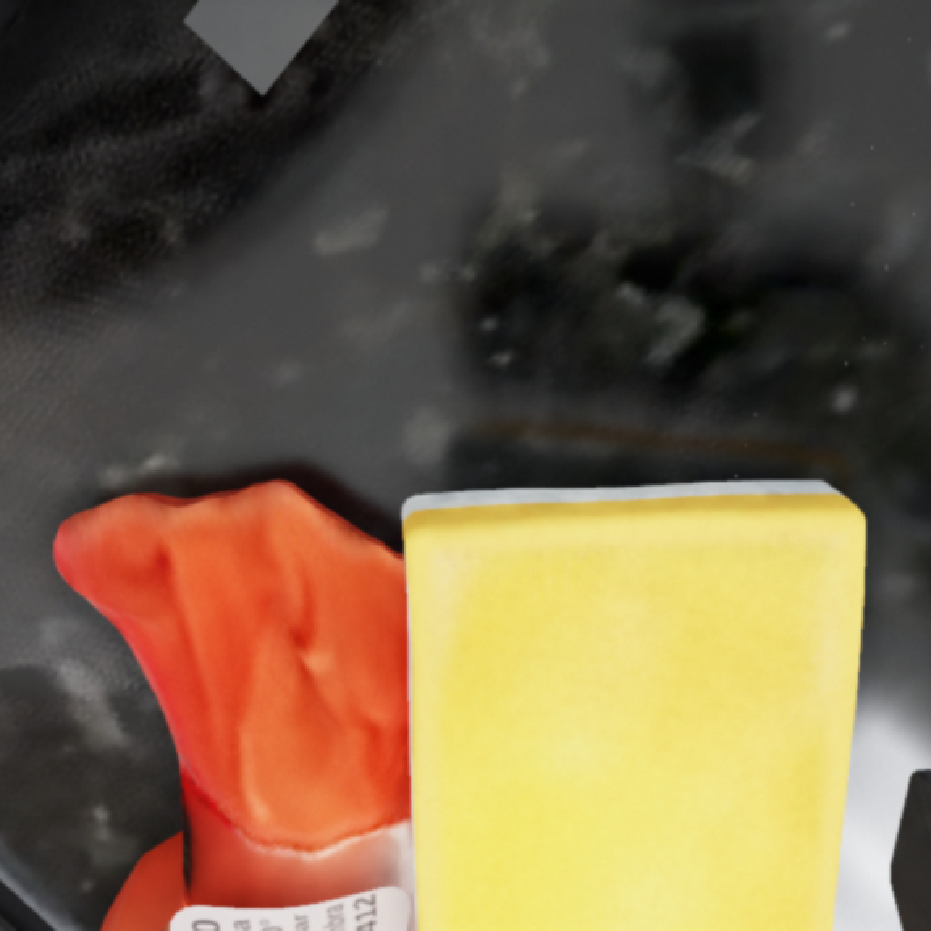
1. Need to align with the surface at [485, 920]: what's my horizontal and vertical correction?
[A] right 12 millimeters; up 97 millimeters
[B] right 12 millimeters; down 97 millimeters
B
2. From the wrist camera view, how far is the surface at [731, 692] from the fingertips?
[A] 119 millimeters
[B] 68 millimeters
A
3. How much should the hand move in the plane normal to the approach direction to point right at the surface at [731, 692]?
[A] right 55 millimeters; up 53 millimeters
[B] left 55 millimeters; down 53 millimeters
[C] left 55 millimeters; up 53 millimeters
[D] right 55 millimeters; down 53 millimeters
D
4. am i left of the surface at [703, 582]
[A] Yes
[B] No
A
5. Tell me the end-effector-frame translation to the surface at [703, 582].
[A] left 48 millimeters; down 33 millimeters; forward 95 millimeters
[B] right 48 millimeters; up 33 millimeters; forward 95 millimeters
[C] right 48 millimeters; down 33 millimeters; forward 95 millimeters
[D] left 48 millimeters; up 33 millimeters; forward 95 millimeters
C
